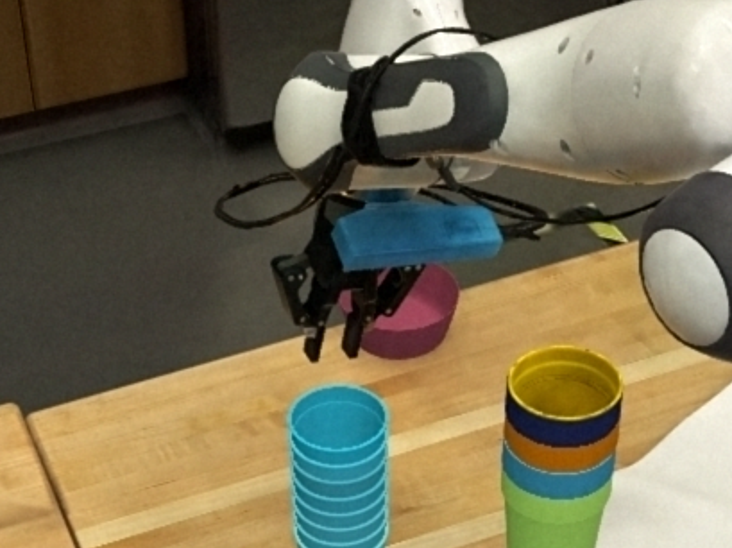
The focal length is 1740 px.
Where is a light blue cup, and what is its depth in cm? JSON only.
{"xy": [346, 436], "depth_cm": 136.8}
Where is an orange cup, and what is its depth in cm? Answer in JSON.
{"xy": [548, 453], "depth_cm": 132.5}
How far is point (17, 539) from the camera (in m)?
1.58
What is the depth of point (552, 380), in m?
1.38
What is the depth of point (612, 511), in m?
1.54
